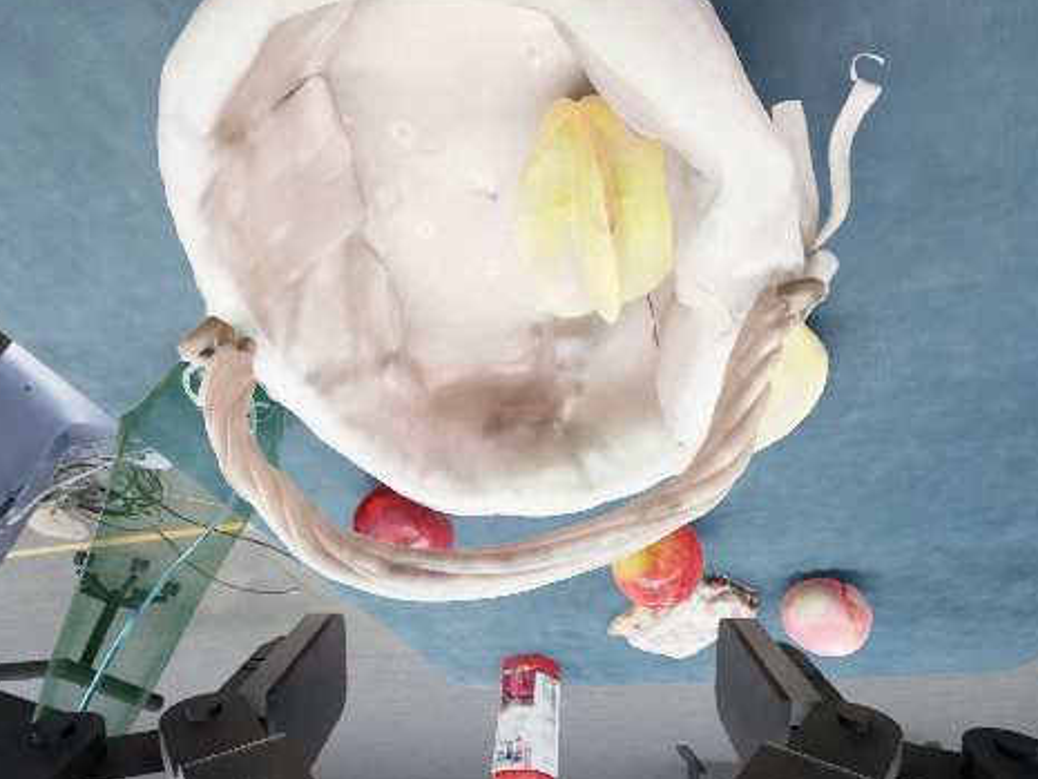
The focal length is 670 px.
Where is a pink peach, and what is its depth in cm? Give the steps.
Position in the image: (831, 617)
Edge pixels: (825, 578), (825, 656)
Apparent size = 656 − 578 = 78 px
True size ≈ 6.7 cm
Distance from the camera = focal length × true size / apparent size = 670 × 6.7 / 78 = 57.6 cm
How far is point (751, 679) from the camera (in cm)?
11.9
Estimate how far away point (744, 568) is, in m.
0.62
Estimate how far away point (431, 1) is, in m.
0.24
